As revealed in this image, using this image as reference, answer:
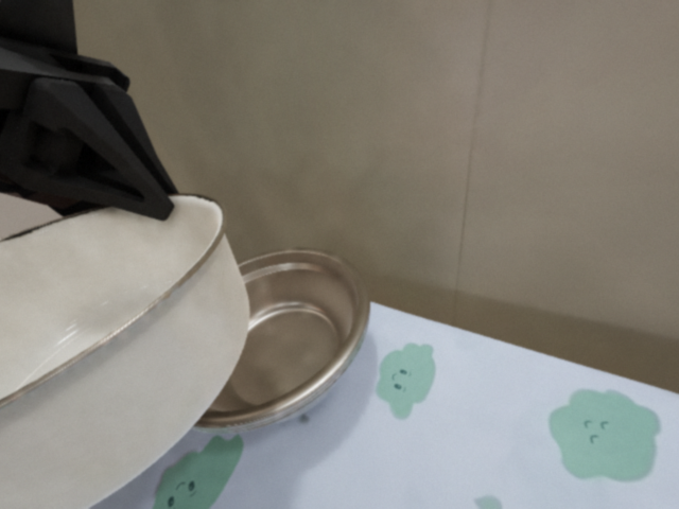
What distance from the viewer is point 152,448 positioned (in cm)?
9.2

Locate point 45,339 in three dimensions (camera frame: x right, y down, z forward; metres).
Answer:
(-0.192, 0.054, 0.160)

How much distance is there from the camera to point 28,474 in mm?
68

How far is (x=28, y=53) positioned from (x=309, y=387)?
0.23 metres

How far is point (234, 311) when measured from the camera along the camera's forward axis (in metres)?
0.12

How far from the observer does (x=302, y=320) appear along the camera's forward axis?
284 millimetres

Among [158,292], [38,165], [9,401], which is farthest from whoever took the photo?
[158,292]

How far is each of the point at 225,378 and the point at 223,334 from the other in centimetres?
2.2

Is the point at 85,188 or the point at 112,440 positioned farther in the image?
the point at 85,188

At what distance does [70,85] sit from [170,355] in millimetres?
155

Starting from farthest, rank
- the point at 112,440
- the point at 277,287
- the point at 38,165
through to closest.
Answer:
the point at 277,287 → the point at 38,165 → the point at 112,440

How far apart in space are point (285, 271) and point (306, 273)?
24mm

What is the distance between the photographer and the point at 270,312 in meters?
0.30

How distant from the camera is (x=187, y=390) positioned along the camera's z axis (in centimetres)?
9.9

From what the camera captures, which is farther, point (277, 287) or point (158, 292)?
point (277, 287)

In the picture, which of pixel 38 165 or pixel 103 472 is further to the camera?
pixel 38 165

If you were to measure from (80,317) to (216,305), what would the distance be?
0.478 ft

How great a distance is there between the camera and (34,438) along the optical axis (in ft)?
0.22

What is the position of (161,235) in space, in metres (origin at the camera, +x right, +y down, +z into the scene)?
(-0.132, -0.013, 0.183)

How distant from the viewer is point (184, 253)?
190mm

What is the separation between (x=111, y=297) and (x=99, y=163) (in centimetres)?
9.4

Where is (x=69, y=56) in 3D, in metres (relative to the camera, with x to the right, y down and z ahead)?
(-0.165, -0.117, 0.150)

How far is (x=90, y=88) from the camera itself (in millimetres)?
149
